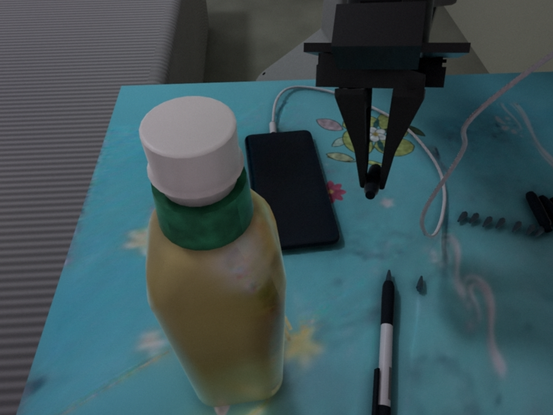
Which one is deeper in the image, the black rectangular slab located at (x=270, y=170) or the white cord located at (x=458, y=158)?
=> The black rectangular slab
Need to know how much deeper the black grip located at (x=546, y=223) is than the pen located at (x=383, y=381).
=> Around 100 millimeters
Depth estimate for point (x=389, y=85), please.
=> Around 266 millimeters
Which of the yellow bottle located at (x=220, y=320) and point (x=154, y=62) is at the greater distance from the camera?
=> Point (x=154, y=62)
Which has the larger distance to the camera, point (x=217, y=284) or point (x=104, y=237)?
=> Point (x=104, y=237)
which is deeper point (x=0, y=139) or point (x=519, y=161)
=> Point (x=0, y=139)
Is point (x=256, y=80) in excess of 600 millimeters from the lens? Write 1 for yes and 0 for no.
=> 1
